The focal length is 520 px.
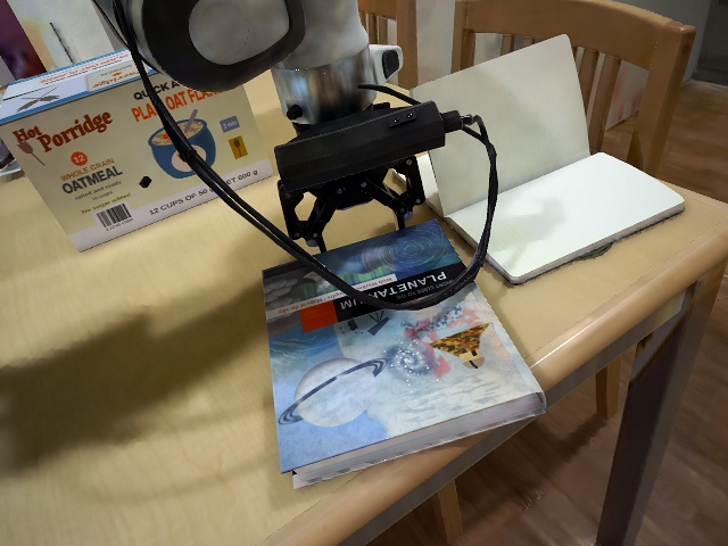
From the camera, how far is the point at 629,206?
0.54m

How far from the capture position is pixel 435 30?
1778mm

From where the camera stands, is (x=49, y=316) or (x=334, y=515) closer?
(x=334, y=515)

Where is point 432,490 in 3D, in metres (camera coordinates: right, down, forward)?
(0.062, 0.195, 0.466)

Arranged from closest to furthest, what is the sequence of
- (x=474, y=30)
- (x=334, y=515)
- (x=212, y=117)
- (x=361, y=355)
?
(x=334, y=515)
(x=361, y=355)
(x=212, y=117)
(x=474, y=30)

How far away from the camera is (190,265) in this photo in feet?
2.11

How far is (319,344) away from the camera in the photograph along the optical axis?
0.46 meters

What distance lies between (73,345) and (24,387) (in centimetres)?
6.0

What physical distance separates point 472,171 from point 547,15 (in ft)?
1.51

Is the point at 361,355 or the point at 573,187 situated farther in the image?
the point at 573,187

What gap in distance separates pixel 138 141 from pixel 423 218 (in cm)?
38.5

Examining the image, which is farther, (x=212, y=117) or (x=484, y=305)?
(x=212, y=117)

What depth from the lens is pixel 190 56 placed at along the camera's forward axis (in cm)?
35.0

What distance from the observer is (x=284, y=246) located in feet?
1.15

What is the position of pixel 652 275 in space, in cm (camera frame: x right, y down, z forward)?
(26.6, 0.3, 48.0)

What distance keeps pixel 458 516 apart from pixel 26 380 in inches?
31.90

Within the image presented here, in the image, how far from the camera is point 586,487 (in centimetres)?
109.8

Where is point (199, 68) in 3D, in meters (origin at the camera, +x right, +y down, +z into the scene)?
(-0.113, -0.140, 0.358)

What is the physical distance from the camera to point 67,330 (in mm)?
591

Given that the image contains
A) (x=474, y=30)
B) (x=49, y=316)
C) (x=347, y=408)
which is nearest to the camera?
(x=347, y=408)

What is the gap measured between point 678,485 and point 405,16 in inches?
44.89

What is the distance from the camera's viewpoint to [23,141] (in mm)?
624

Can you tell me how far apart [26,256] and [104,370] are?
13.04 inches
